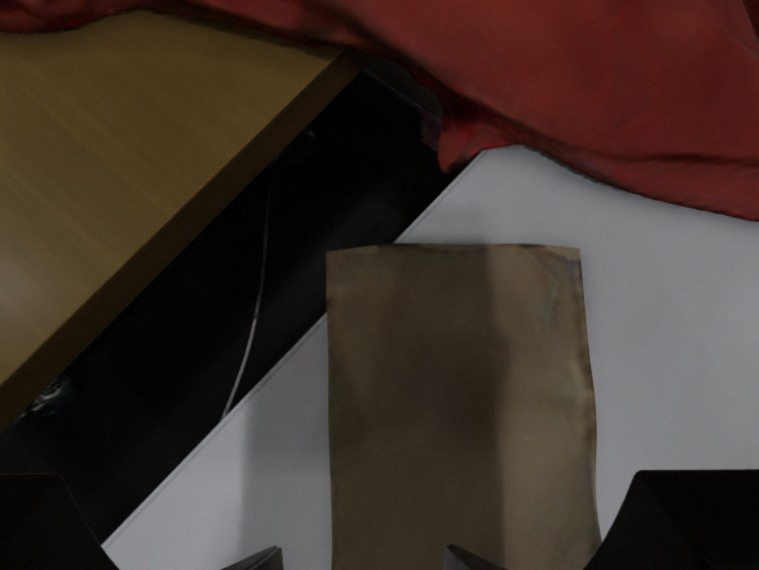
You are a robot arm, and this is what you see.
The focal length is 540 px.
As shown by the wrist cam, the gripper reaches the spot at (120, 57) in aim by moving up.
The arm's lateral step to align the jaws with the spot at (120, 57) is 0.12 m left.
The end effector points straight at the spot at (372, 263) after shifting 0.00 m right and 0.04 m up.
